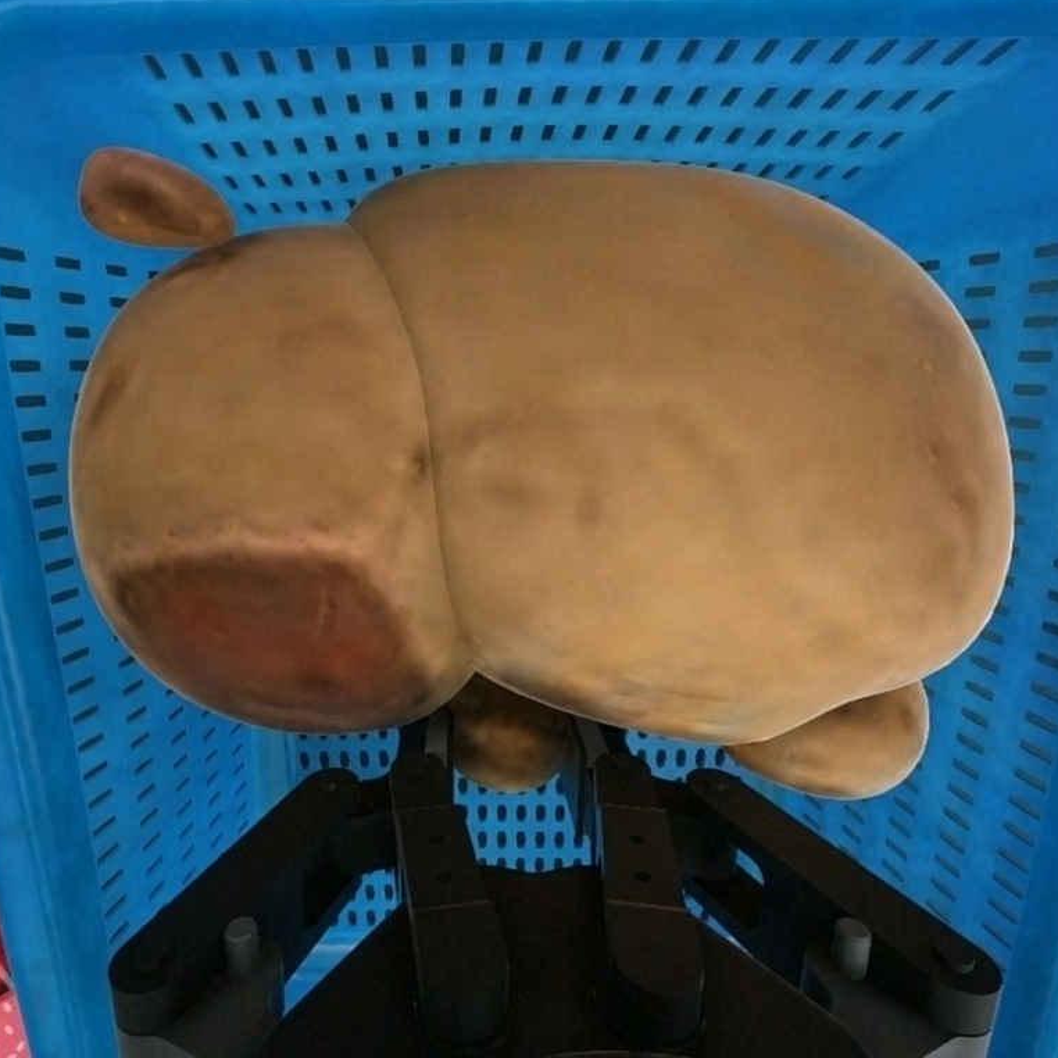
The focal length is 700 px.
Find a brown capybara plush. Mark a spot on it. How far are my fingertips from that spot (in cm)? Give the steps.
Where the fingertips would meet: at (506, 727), depth ≈ 19.2 cm
Brown capybara plush: at (489, 417), depth ≈ 12.3 cm
Forward = object depth − fingertip depth = 12.3 − 19.2 = -6.9 cm
Right of the fingertips ≈ -0.8 cm
Down from the fingertips ≈ -7.4 cm
Total distance = √(forward² + right² + down²) = √((-6.9)² + (-0.8)² + (-7.4)²) = 10.1 cm
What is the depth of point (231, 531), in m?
0.12
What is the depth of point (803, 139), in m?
0.17
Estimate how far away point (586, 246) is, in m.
0.12
